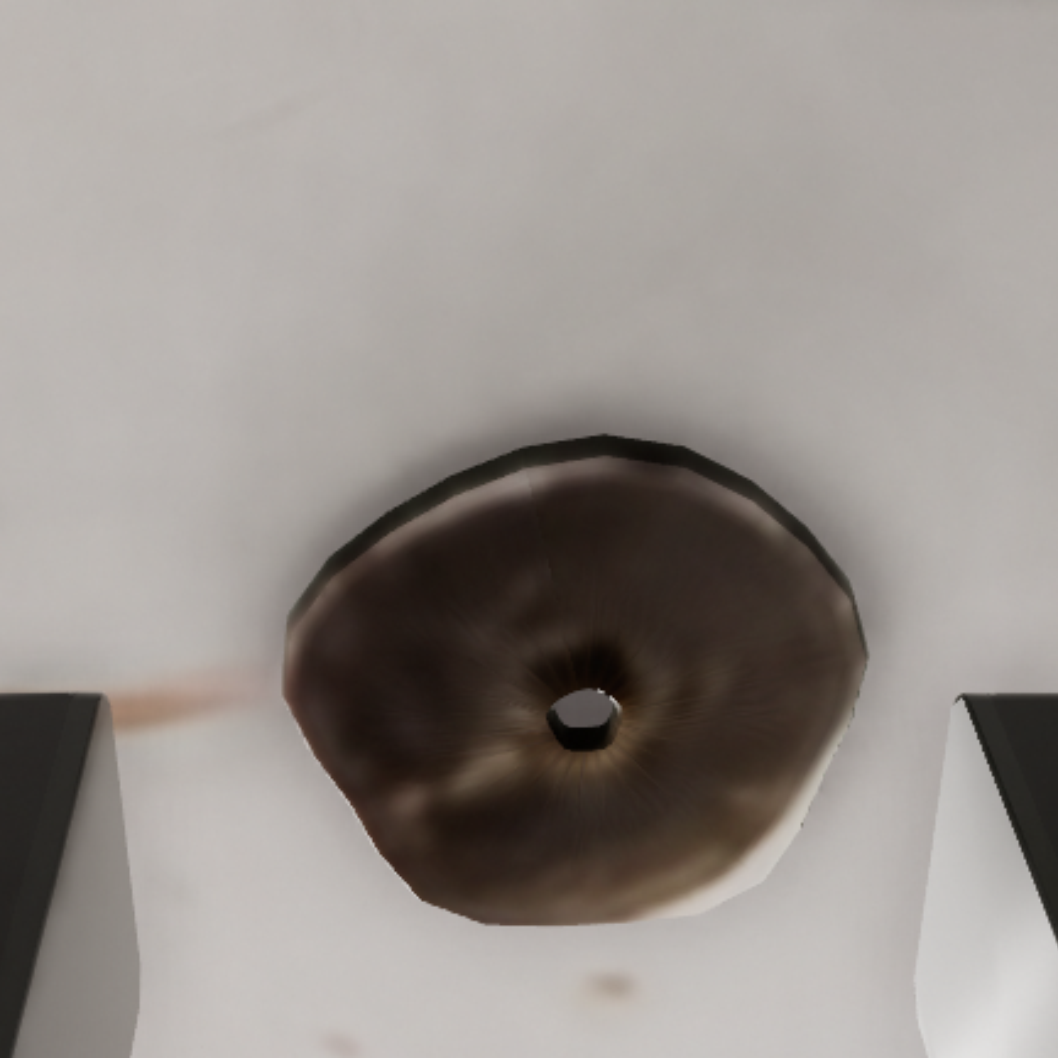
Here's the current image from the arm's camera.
**Question:** What's the grasp width for the dark brown washer located at (439, 696)?
A. 5.0 centimetres
B. 3.2 centimetres
**Answer:** B

**Question:** Let me know the depth of the dark brown washer located at (439, 696).
A. 21.2 centimetres
B. 3.5 centimetres
C. 6.4 centimetres
D. 11.7 centimetres
**Answer:** D

